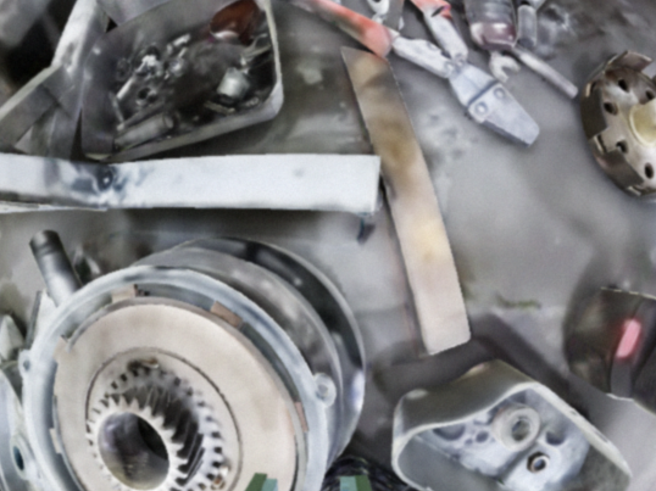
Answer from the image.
In this picture, how far from the camera is the flat brown bar @ (384, 98)?
Estimated at 23.5 cm.

Work out which of pixel (204, 312) and pixel (515, 56) is closer to the camera.
Pixel (204, 312) is closest.

What's the depth of the brown clutch assembly @ (645, 126) in this frame?
I'd say 19.0 cm.

In this photo, does the cordless drill @ (611, 349) lie less than 30 cm from the point the shot was taken from? Write 1 for yes and 0 for no.
1

What is the distance between the camera and the pliers @ (466, 90)?
22.8 cm, roughly.

